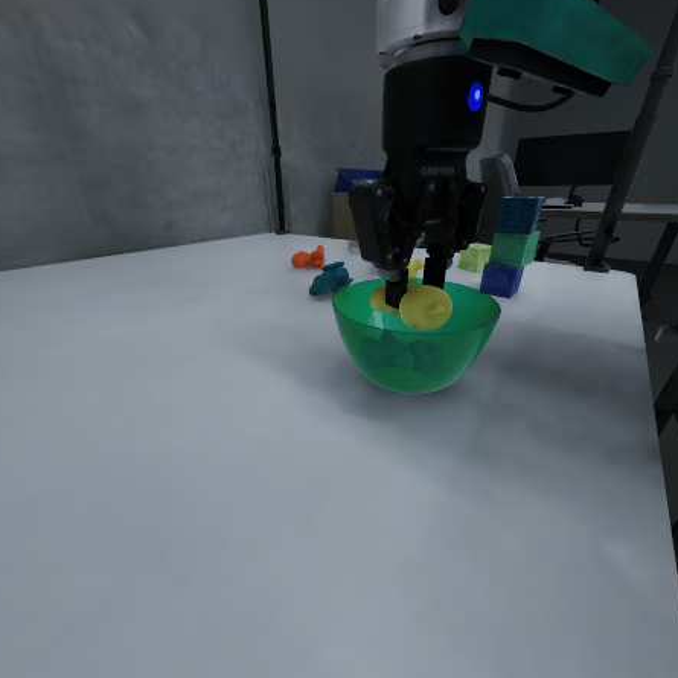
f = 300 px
* **estimated depth of the surface at (340, 415) (m):** 0.266
* **estimated depth of the blue block near (505, 281) (m):** 0.520
* **estimated depth of the surface at (76, 153) (m):** 0.822
* **estimated depth of the surface at (46, 28) (m):** 0.728
* **estimated depth of the surface at (532, 590) (m):** 0.148
* **estimated depth of the surface at (279, 204) (m):** 1.245
* **range to the surface at (492, 220) (m):** 1.822
* **the surface at (404, 526) depth (from camera) (m):** 0.178
